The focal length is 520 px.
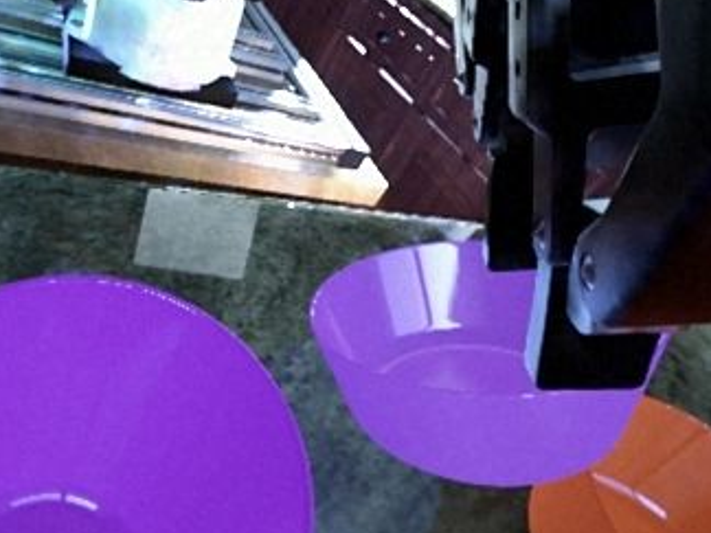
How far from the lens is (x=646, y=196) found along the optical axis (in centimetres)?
6.9

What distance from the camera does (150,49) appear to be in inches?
17.47

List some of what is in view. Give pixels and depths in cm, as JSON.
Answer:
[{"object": "purple container", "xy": [77, 461], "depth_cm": 13.6}]

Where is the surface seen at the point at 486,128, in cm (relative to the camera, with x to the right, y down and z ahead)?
(2.7, -3.5, 14.0)

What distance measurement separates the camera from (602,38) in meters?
0.09

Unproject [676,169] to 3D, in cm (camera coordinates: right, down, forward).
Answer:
(2.9, -1.0, 6.2)

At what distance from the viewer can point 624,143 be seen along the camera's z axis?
0.325 ft

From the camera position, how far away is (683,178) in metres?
0.06

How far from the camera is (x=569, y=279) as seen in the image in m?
0.11

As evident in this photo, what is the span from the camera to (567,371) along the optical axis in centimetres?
13.0

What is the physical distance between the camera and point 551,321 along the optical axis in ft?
0.40
